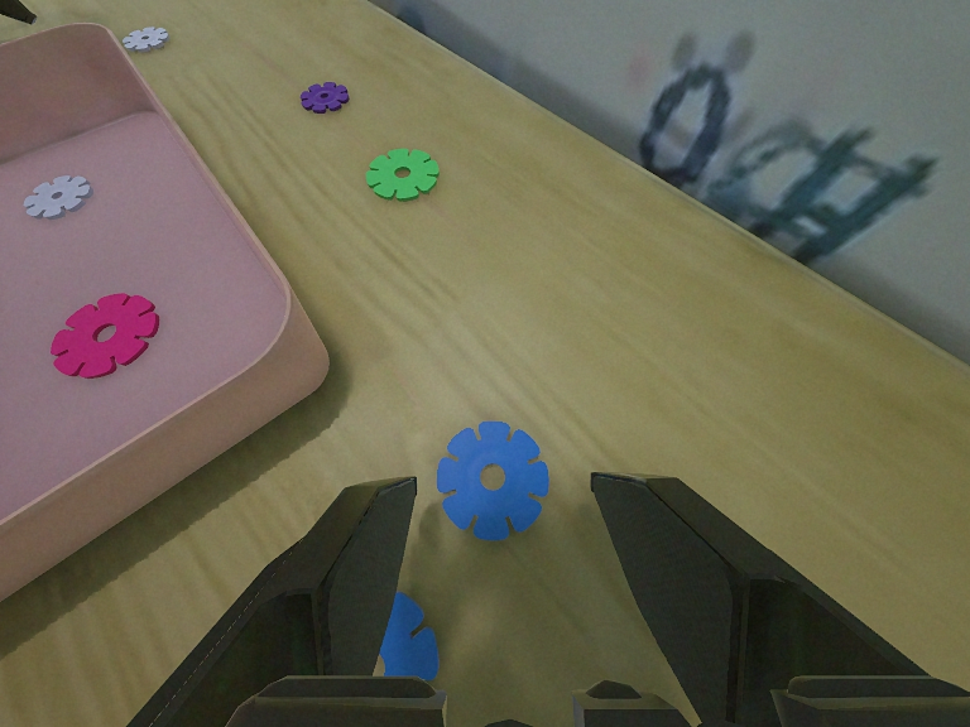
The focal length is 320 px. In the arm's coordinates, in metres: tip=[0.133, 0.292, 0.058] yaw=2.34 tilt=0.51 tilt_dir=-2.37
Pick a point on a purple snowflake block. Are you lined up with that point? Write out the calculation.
Purple snowflake block: pixel (335, 96)
Where the gripper would land: (501, 488)
Gap right in the picture ≈ -0.107 m
Gap up in the picture ≈ 0.245 m
Picture right, in the arm's axes = (cos(yaw), sin(yaw)) = (cos(2.34), sin(2.34)) = (-0.696, 0.718)
Picture up, in the arm's axes = (-sin(yaw), cos(yaw)) = (-0.718, -0.696)
Move = gap right × picture right + gap up × picture up = -0.107 × (-0.696, 0.718) + 0.245 × (-0.718, -0.696) = (-0.101, -0.247) m
New position = tip + move = (0.133, 0.292) + (-0.101, -0.247) = (0.032, 0.045) m
Length of the move = √((-0.101)² + (-0.247)²) = 0.267 m
Lined up (within 0.02 m)? 0.267 ≥ 0.02, so no
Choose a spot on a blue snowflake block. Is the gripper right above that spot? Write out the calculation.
Blue snowflake block: pixel (485, 452)
Where the gripper would land: (501, 488)
Gap right in the picture ≈ -0.006 m
Gap up in the picture ≈ 0.013 m
Picture right, in the arm's axes = (cos(yaw), sin(yaw)) = (cos(2.34), sin(2.34)) = (-0.696, 0.718)
Picture up, in the arm's axes = (-sin(yaw), cos(yaw)) = (-0.718, -0.696)
Move = gap right × picture right + gap up × picture up = -0.006 × (-0.696, 0.718) + 0.013 × (-0.718, -0.696) = (-0.005, -0.013) m
New position = tip + move = (0.133, 0.292) + (-0.005, -0.013) = (0.128, 0.279) m
Length of the move = √((-0.005)² + (-0.013)²) = 0.014 m
Lined up (within 0.02 m)? 0.014 < 0.02, so yes
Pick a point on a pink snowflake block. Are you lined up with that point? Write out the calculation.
Pink snowflake block: pixel (78, 343)
Where the gripper would land: (501, 488)
Gap right in the picture ≈ -0.183 m
Gap up in the picture ≈ 0.059 m
Picture right, in the arm's axes = (cos(yaw), sin(yaw)) = (cos(2.34), sin(2.34)) = (-0.696, 0.718)
Picture up, in the arm's axes = (-sin(yaw), cos(yaw)) = (-0.718, -0.696)
Move = gap right × picture right + gap up × picture up = -0.183 × (-0.696, 0.718) + 0.059 × (-0.718, -0.696) = (0.085, -0.172) m
New position = tip + move = (0.133, 0.292) + (0.085, -0.172) = (0.218, 0.120) m
Length of the move = √(0.085² + (-0.172)²) = 0.192 m
Lined up (within 0.02 m)? 0.192 ≥ 0.02, so no
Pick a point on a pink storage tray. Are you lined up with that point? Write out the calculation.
Pink storage tray: pixel (220, 270)
Where the gripper would land: (501, 488)
Gap right in the picture ≈ -0.137 m
Gap up in the picture ≈ 0.100 m
Picture right, in the arm's axes = (cos(yaw), sin(yaw)) = (cos(2.34), sin(2.34)) = (-0.696, 0.718)
Picture up, in the arm's axes = (-sin(yaw), cos(yaw)) = (-0.718, -0.696)
Move = gap right × picture right + gap up × picture up = -0.137 × (-0.696, 0.718) + 0.100 × (-0.718, -0.696) = (0.024, -0.168) m
New position = tip + move = (0.133, 0.292) + (0.024, -0.168) = (0.157, 0.124) m
Length of the move = √(0.024² + (-0.168)²) = 0.170 m
Lined up (within 0.02 m)? 0.170 ≥ 0.02, so no
